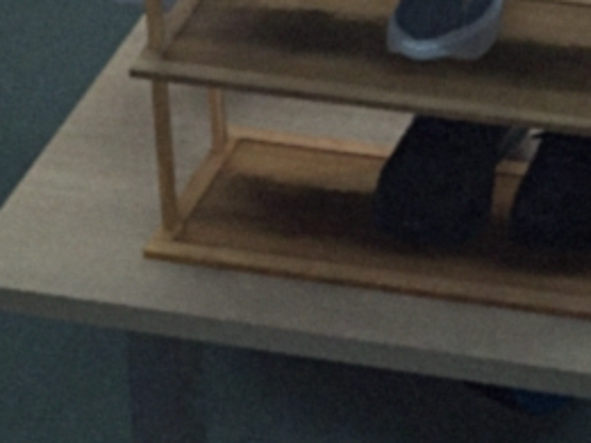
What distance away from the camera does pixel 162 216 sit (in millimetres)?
4226

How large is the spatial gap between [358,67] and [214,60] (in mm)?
124

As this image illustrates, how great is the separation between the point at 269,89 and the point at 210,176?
248 mm

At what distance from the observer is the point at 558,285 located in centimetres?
414.0

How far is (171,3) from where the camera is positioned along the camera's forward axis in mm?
4342

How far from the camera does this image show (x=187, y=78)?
13.459ft

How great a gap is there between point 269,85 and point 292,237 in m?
0.192

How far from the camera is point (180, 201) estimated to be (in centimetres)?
427.8

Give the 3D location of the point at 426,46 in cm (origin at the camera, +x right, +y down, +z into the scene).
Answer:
(11.0, -14.7, 406.6)

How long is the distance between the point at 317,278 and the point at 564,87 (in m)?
0.282

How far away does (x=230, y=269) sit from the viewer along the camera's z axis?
4190 millimetres

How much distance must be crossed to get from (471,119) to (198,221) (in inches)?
12.97

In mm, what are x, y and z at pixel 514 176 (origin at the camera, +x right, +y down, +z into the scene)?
(195, -40, 4299)

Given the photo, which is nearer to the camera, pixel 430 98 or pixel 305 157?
pixel 430 98

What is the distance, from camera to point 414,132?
4.230 metres

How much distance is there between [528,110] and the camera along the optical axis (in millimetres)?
4030

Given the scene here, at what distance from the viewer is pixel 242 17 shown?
13.756ft

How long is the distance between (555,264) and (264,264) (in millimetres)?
251

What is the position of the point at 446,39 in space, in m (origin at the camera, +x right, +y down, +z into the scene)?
(0.127, -0.153, 4.068)
